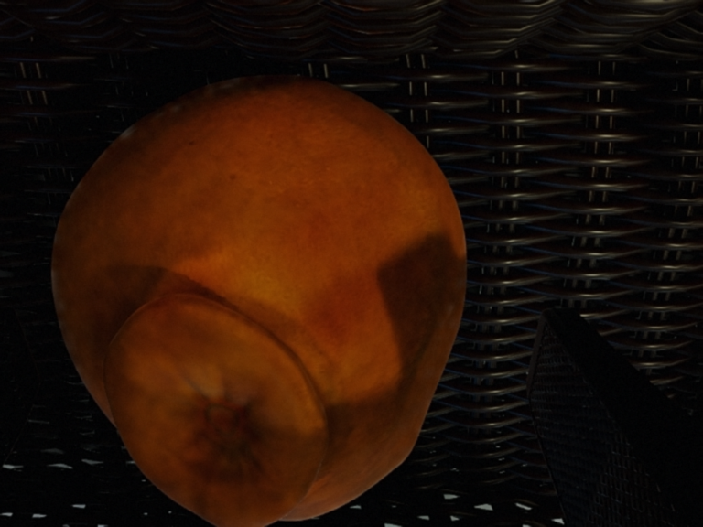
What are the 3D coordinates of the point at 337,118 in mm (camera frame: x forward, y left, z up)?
(111, 2, 25)

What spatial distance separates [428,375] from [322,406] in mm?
38

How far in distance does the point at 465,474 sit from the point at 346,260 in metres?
0.115

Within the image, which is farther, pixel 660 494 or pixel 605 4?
pixel 605 4

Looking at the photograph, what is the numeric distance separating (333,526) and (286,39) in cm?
13.3

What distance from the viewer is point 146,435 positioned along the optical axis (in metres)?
0.090

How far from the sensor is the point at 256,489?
9.0 cm

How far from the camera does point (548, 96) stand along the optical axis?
13.5 centimetres

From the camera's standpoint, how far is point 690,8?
108 millimetres

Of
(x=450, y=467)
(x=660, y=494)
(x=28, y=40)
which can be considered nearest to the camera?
(x=660, y=494)

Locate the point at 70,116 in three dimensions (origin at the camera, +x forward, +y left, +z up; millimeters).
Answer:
(139, 62, 32)

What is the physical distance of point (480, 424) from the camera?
0.174m

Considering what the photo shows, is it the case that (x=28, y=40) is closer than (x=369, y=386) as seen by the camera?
No

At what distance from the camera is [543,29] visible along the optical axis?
0.394 feet

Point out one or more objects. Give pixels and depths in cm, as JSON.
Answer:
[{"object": "orange fruit", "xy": [310, 316], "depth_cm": 9.5}]

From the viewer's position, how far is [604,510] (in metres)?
0.095

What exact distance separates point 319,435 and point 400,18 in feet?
0.229

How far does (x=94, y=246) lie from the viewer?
3.89 inches
